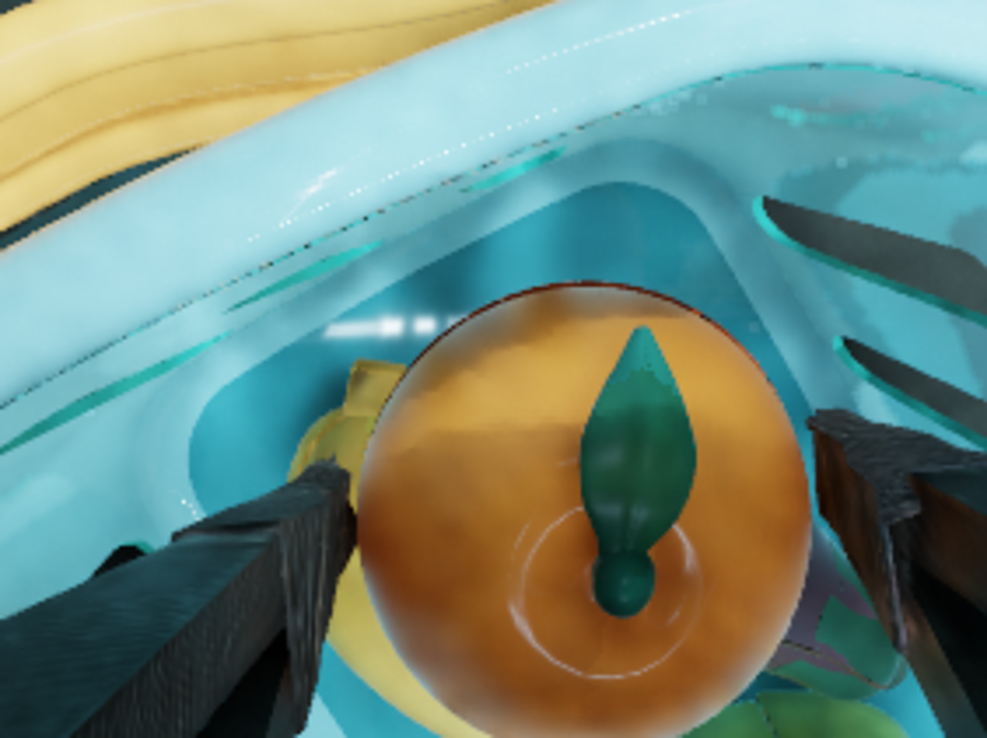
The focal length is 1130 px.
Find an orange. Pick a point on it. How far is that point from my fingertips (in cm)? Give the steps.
Where the fingertips would meet: pixel (583, 459), depth ~ 14.9 cm
Orange: pixel (551, 484), depth ~ 12.3 cm
Ahead = object depth - fingertip depth = 12.3 - 14.9 = -2.6 cm
Right of the fingertips ~ -0.3 cm
Down from the fingertips ~ -0.3 cm
Total distance = sqrt(ahead**2 + right**2 + down**2) = sqrt((-2.6)**2 + (-0.3)**2 + (-0.3)**2) = 2.6 cm
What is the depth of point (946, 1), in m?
0.083
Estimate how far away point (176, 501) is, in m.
0.216
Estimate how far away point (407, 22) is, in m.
0.087
